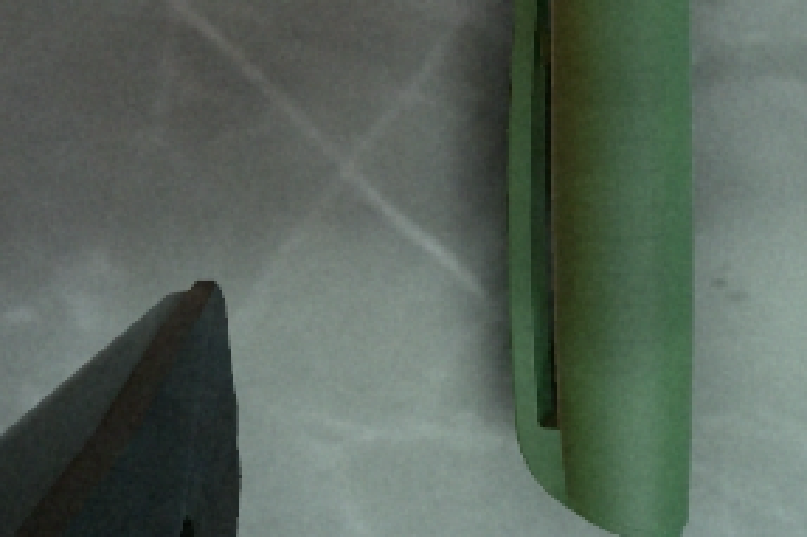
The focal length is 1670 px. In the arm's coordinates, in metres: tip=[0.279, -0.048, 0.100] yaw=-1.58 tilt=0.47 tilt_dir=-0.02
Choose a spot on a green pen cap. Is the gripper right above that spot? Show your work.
Green pen cap: at (625, 111)
Spot straight below the gripper: (570, 262)
Gap right in the picture ≈ 0.005 m
Gap up in the picture ≈ 0.015 m
Picture right, in the arm's axes = (cos(yaw), sin(yaw)) = (cos(-1.58), sin(-1.58)) = (-0.009, -1.000)
Picture up, in the arm's axes = (-sin(yaw), cos(yaw)) = (1.000, -0.009)
Move = gap right * picture right + gap up * picture up = 0.005 * (-0.009, -1.000) + 0.015 * (1.000, -0.009) = (0.015, -0.005) m
New position = tip + move = (0.279, -0.048) + (0.015, -0.005) = (0.294, -0.053) m
Distance to move = sqrt(0.015^2 + (-0.005)^2) = 0.016 m
Lined up (within 0.02 m)? 0.016 < 0.02, so yes
